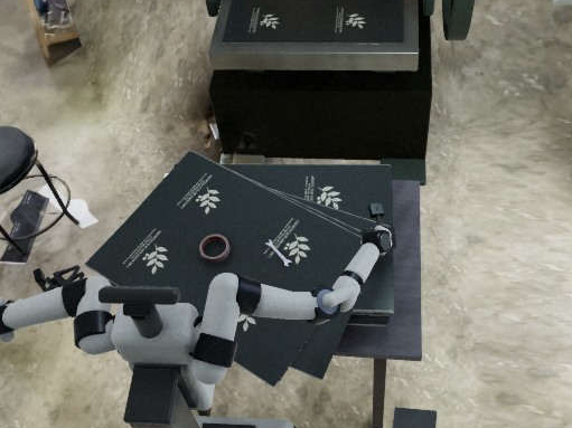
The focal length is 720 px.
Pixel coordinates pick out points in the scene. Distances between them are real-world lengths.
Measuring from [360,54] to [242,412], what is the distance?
1513 millimetres

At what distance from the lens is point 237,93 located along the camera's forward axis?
10.850 feet

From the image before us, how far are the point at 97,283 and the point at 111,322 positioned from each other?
110 millimetres

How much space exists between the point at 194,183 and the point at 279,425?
3.109ft

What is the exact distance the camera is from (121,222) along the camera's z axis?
352.0cm

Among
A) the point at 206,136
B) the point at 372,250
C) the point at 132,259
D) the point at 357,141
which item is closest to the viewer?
the point at 372,250

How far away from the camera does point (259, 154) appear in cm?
365.8

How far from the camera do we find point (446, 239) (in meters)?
3.311

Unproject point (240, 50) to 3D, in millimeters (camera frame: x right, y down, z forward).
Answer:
(-190, -675, 2951)

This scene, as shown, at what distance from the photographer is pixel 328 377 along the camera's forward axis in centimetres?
298.0

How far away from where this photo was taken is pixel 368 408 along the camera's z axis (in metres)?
2.893

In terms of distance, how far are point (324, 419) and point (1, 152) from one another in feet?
5.850

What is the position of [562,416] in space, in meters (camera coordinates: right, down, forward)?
(1.048, 0.766, 2.816)

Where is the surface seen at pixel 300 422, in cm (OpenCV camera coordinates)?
(5.6, 81.7, 288.1)

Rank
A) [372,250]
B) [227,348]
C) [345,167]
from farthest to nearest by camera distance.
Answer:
1. [345,167]
2. [372,250]
3. [227,348]

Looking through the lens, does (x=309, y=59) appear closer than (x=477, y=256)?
Yes

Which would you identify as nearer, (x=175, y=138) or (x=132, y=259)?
(x=132, y=259)

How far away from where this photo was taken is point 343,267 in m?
2.237

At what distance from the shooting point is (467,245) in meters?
3.285

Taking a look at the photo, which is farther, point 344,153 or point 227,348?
point 344,153

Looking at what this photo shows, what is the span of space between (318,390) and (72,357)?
3.503ft

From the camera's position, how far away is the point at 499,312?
3.083m

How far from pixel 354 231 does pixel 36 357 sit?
5.375 feet
